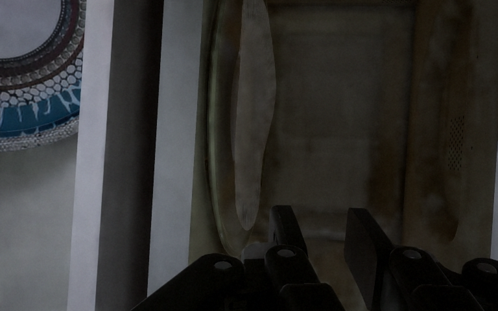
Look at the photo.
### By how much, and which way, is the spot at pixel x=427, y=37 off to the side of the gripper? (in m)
It comes to 0.184 meters right.

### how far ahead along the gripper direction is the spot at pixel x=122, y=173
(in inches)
About 5.2 inches along the axis.

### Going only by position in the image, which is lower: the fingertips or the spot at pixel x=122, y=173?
In the image, the fingertips appear lower than the spot at pixel x=122, y=173.

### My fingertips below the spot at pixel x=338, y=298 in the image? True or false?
False.

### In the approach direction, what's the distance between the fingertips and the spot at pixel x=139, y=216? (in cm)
That'd be 15.3 centimeters.

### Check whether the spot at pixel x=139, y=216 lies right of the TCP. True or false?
false

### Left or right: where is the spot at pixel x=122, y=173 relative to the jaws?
Left, I think.

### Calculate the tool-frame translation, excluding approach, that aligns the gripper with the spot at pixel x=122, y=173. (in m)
Go 0.106 meters left and 0.019 meters down.

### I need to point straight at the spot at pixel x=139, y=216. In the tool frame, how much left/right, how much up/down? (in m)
Go 0.102 meters left and 0.059 meters down.

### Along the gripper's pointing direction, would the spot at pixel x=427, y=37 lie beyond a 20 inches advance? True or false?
false

